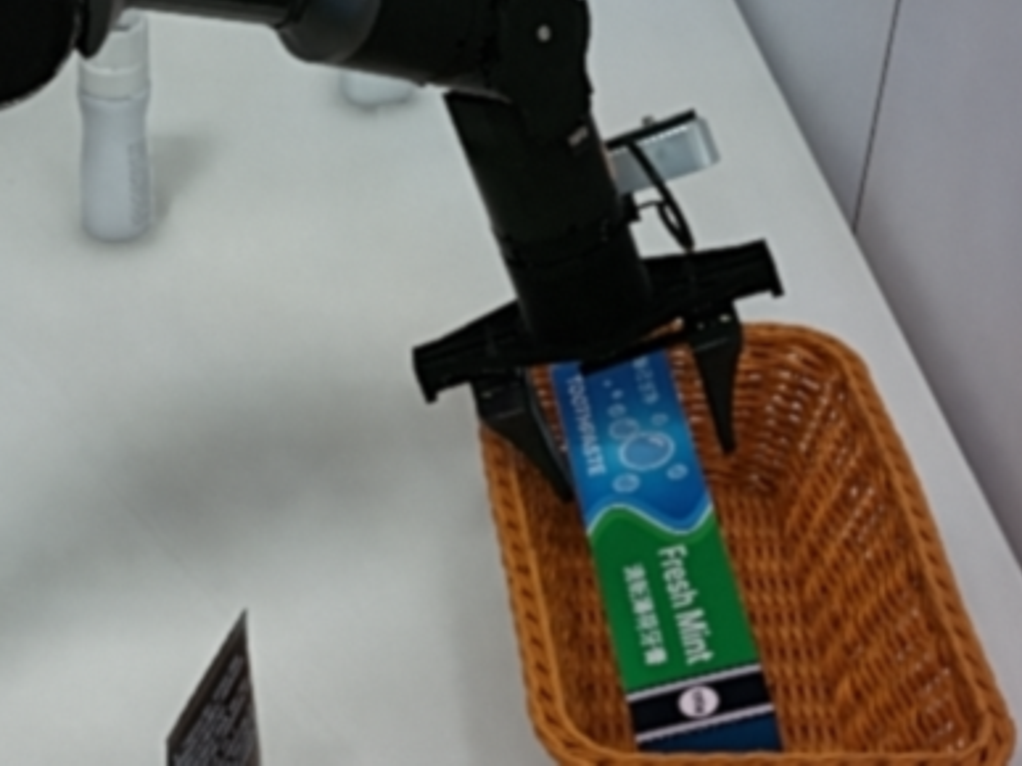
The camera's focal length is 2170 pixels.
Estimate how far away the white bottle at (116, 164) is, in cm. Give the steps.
Physical size ≈ 4.2 cm
Edge pixels: (79, 165), (149, 164)
Apparent size = √((149 − 79)² + (165 − 164)²) = 70 px
Distance = focal length × physical size ÷ apparent size = 2170 × 4.2 ÷ 70 = 130.2 cm
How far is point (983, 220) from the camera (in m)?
1.140
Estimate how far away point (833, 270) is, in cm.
128.8
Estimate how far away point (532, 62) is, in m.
0.870
